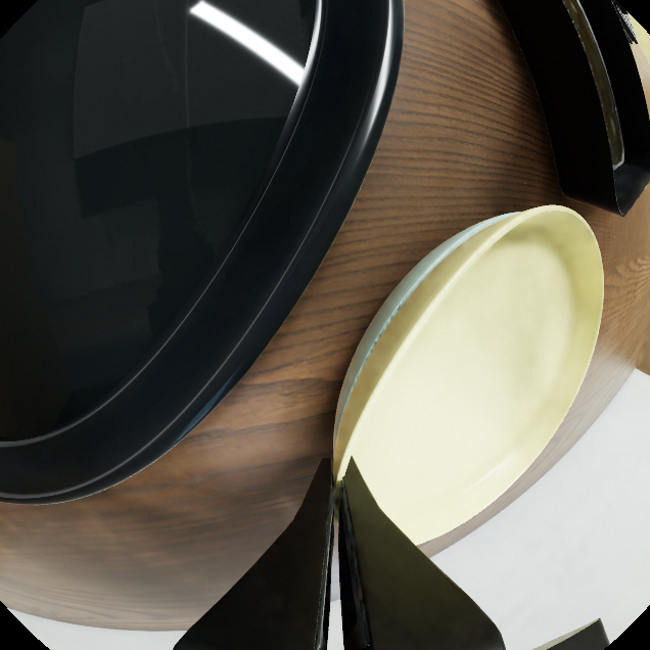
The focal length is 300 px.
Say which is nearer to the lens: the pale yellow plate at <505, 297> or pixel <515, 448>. pale yellow plate at <505, 297>
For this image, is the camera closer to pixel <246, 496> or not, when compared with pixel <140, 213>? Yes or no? no
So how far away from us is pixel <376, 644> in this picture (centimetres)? 2.4
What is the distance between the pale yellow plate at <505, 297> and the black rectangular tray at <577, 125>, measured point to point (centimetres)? 11.4
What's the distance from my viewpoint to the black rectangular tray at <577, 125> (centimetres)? 9.1
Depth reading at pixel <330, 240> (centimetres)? 7.4
